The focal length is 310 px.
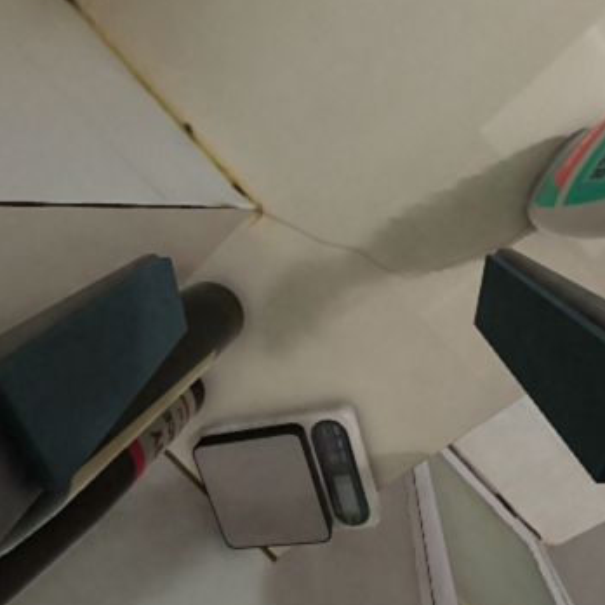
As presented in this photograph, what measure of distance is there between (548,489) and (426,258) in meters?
1.356

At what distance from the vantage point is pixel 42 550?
0.677ft

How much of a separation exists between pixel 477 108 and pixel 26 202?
280 millimetres

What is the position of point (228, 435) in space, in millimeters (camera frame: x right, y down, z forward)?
(-68, 126, 336)

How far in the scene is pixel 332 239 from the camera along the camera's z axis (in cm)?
27.2

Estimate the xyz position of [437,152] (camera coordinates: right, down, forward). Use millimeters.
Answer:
(114, -128, 228)

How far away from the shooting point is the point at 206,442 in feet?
1.109

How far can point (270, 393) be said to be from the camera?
33.8 centimetres

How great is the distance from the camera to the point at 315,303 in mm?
295

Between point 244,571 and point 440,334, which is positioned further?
point 244,571

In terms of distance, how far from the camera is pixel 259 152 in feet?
0.865

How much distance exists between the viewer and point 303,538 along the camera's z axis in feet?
1.120

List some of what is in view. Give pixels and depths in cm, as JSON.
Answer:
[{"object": "kitchen scale", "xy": [324, 454], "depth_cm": 32.1}]

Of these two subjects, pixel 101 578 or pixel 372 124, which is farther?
pixel 101 578

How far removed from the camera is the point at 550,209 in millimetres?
184

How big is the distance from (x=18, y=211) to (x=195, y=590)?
371mm

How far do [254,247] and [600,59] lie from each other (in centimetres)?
31.1

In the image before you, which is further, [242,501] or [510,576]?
[510,576]
